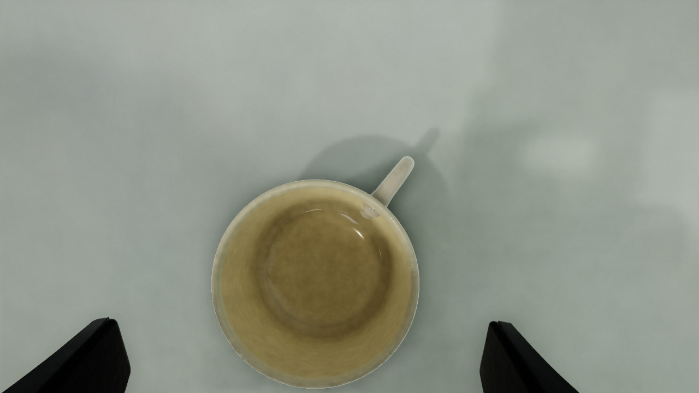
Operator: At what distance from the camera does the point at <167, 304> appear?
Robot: 163 millimetres
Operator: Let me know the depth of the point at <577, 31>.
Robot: 166 millimetres
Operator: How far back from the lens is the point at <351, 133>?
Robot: 165 millimetres
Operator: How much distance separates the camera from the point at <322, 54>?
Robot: 166 millimetres
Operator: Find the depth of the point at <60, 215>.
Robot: 165 millimetres
